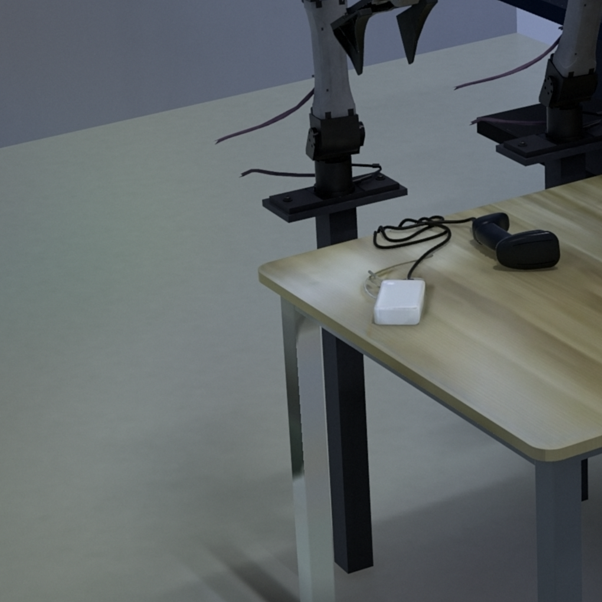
Which sits closer to the camera, the white power bank located at (387, 308) or the spot at (376, 173), in this frame?

The white power bank located at (387, 308)

camera to the dark barcode scanner located at (527, 248) distance pls
Report lengths in m.

3.42 meters

What is the depth value of the black scanner cable located at (421, 223)? Report lengths in m.

3.62 meters

how far between the white power bank located at (387, 308) and the black scanner cable located at (421, 223)
Report lengths in m.

0.38 meters

How far away does the spot at (552, 72) sit from the point where this was shot? Report lengths in m.

3.87 meters

